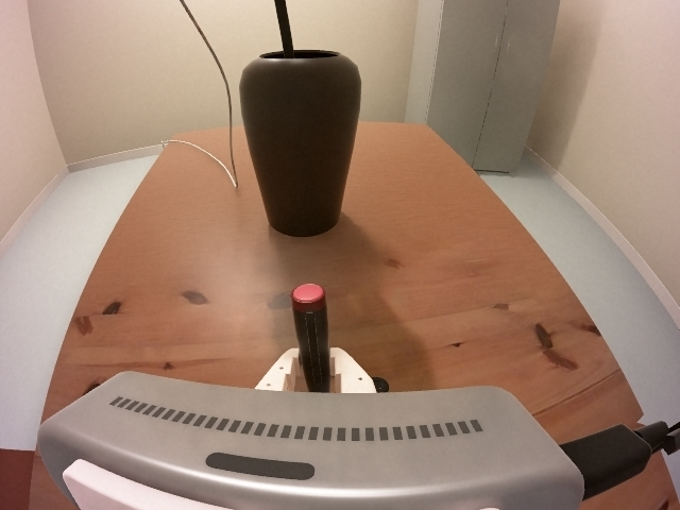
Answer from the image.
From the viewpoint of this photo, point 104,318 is 33.9 centimetres away.
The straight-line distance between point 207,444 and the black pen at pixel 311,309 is 7.8 centimetres.
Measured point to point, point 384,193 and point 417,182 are 9.1 centimetres apart.
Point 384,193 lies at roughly 57.3 centimetres from the camera.
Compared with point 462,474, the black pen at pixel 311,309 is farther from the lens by 8.3 centimetres.
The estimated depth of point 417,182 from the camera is 61.3 centimetres.
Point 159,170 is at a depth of 63.5 centimetres.
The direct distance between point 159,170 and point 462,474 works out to 78.0 centimetres.
